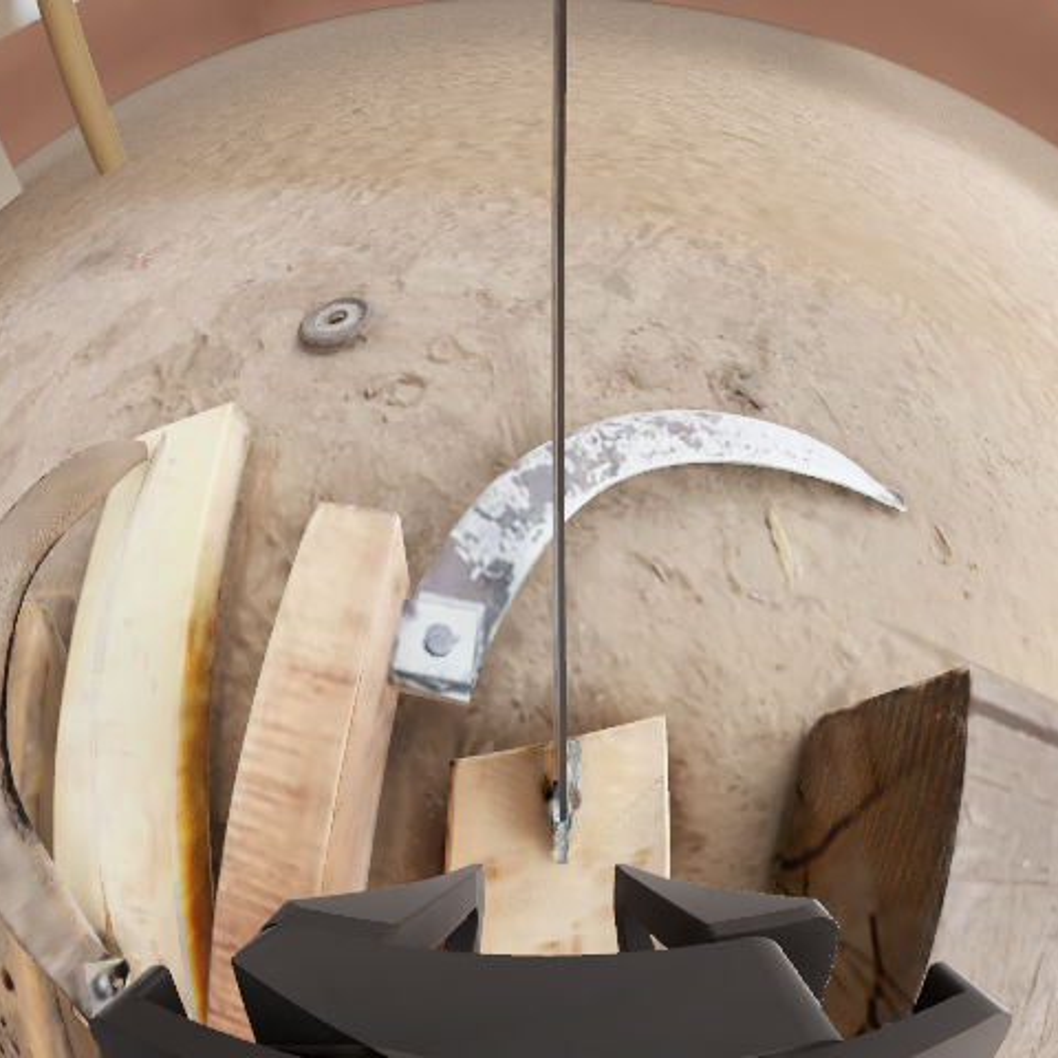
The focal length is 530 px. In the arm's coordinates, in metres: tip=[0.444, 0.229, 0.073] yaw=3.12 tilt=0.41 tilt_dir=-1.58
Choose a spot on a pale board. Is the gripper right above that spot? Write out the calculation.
Pale board: at (527, 803)
Where the gripper would land: (549, 868)
Gap right in the image ≈ -0.008 m
Gap up in the image ≈ 0.024 m
Image right, in the arm's axes = (cos(yaw), sin(yaw)) = (cos(3.12), sin(3.12)) = (-1.000, 0.022)
Image up, in the arm's axes = (-sin(yaw), cos(yaw)) = (-0.022, -1.000)
Move = gap right * image right + gap up * image up = -0.008 * (-1.000, 0.022) + 0.024 * (-0.022, -1.000) = (0.007, -0.024) m
Goal = tip + move = (0.444, 0.229) + (0.007, -0.024) = (0.451, 0.205) m
Length of the move = sqrt(0.007^2 + (-0.024)^2) = 0.025 m
Lined up (within 0.02 m)? 0.025 >= 0.02, so no
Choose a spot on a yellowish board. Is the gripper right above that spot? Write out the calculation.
Yellowish board: at (106, 768)
Where the gripper would land: (549, 868)
Gap right in the image ≈ -0.196 m
Gap up in the image ≈ 0.011 m
Image right, in the arm's axes = (cos(yaw), sin(yaw)) = (cos(3.12), sin(3.12)) = (-1.000, 0.022)
Image up, in the arm's axes = (-sin(yaw), cos(yaw)) = (-0.022, -1.000)
Move = gap right * image right + gap up * image up = -0.196 * (-1.000, 0.022) + 0.011 * (-0.022, -1.000) = (0.196, -0.015) m
Goal = tip + move = (0.444, 0.229) + (0.196, -0.015) = (0.640, 0.214) m
Length of the move = sqrt(0.196^2 + (-0.015)^2) = 0.197 m
Lined up (within 0.02 m)? 0.197 >= 0.02, so no
